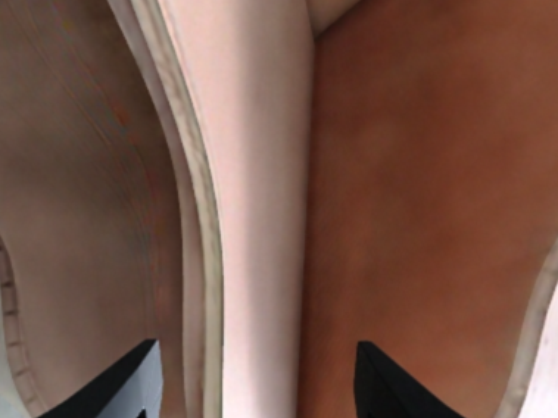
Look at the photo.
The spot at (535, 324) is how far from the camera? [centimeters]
Its depth is about 24.2 cm.
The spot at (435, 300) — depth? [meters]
Roughly 0.293 m.
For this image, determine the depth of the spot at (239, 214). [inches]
It's 8.9 in away.
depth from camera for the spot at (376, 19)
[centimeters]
40.3 cm or so.
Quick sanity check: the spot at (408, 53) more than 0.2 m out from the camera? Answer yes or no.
yes
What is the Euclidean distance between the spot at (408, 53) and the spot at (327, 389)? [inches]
The distance is about 9.6 in.
